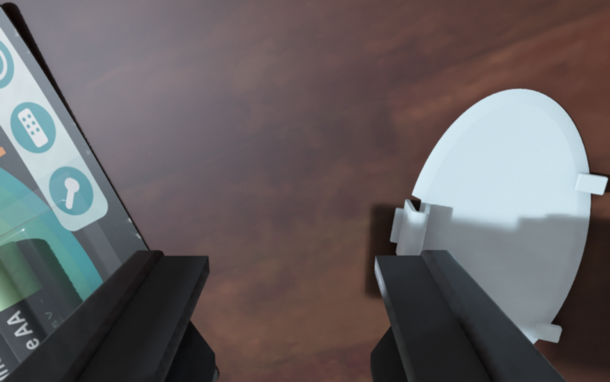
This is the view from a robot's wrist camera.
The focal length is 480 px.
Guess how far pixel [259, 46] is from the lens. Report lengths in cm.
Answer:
Close to 10.8 centimetres.
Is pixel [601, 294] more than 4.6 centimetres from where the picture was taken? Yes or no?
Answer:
yes
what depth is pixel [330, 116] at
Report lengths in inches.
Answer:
It's roughly 4.3 inches from the lens.
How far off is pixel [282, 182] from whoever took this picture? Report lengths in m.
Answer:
Roughly 0.115 metres from the viewpoint.
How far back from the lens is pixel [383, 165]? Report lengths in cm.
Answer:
Looks like 10.9 centimetres.
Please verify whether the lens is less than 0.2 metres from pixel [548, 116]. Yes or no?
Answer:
yes
